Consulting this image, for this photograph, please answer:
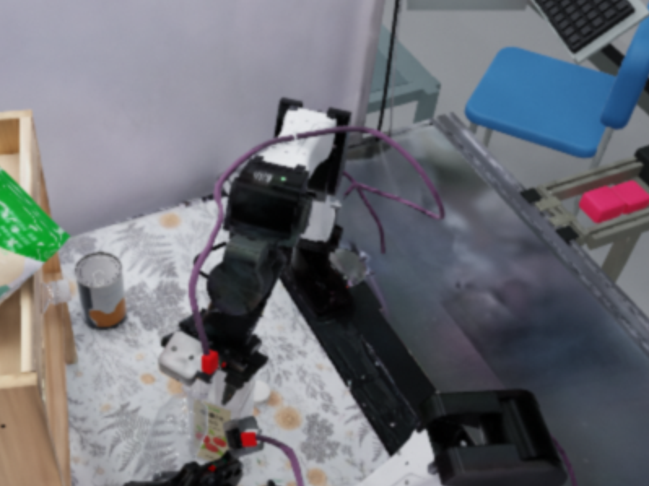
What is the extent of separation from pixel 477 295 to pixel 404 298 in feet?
0.413

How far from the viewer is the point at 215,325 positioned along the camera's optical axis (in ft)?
3.121

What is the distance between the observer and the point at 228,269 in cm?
86.9

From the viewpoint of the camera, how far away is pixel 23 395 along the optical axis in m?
0.768

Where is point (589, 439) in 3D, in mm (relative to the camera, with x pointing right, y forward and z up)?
(393, 1370, -295)

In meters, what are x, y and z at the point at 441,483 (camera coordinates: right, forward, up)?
(0.109, 0.841, -0.226)

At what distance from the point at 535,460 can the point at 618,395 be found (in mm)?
636

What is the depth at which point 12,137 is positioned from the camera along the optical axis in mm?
1031

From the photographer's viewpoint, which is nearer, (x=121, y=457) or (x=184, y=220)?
(x=121, y=457)

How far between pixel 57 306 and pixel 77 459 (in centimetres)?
24.1

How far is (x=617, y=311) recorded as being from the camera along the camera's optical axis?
5.127ft

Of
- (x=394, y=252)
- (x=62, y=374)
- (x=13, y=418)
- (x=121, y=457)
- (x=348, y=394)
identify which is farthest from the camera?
(x=394, y=252)

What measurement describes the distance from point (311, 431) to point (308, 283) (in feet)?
0.915

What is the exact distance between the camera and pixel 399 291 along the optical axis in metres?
1.542

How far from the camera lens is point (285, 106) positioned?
3.687 feet

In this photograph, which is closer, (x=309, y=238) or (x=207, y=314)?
(x=207, y=314)

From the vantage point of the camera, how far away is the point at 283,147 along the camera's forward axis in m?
1.007

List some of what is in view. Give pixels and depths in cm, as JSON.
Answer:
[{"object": "computer keyboard", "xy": [594, 13], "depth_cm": 141.4}, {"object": "tin can", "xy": [96, 311], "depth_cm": 137.3}]
